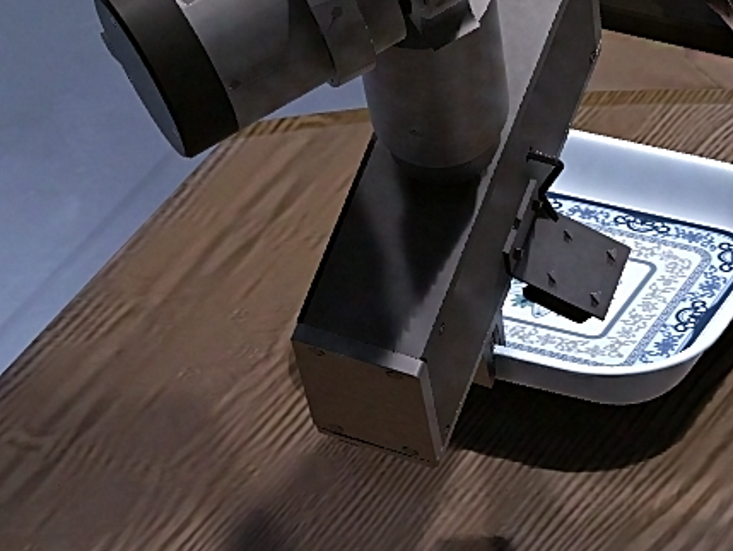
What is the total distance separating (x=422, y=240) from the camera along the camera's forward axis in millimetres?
1368

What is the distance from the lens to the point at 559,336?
1.572 metres

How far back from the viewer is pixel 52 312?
297.5 cm

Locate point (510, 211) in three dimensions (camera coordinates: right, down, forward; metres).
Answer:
(0.046, -0.020, 1.407)

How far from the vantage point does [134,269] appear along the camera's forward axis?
165.0cm

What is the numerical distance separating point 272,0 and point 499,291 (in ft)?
0.752

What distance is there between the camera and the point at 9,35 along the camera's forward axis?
3.295m

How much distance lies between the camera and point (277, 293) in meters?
1.634

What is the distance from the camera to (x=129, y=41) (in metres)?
1.227

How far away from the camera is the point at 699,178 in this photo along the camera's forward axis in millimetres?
1633

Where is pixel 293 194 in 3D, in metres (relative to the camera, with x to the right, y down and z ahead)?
(-0.028, -0.031, 1.693)

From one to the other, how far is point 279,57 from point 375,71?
0.081 metres

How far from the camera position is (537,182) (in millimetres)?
1436

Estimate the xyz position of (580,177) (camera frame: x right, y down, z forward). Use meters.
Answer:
(0.080, -0.037, 1.653)
